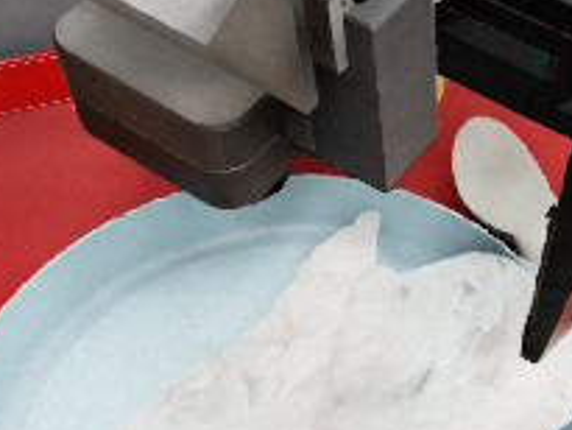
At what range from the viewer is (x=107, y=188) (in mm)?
419

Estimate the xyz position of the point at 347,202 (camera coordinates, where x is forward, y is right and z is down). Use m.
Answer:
(0.387, 0.022, -0.004)

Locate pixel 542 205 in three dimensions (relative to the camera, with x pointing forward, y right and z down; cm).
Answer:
(39.0, 9.2, -0.3)

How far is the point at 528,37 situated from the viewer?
0.209 metres

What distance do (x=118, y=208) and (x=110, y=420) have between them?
87mm

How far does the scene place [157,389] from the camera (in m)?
0.359

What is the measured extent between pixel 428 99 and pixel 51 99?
292mm

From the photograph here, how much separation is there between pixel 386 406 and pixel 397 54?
0.169m

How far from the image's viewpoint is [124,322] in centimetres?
37.6

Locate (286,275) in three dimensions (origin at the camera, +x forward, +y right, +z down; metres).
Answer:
(0.384, 0.001, 0.020)

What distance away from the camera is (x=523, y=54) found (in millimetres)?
210

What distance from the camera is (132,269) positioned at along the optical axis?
38.5cm

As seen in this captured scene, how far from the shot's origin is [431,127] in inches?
7.34

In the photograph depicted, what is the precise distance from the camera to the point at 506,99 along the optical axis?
0.711 ft

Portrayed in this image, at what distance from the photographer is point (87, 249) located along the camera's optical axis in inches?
14.75
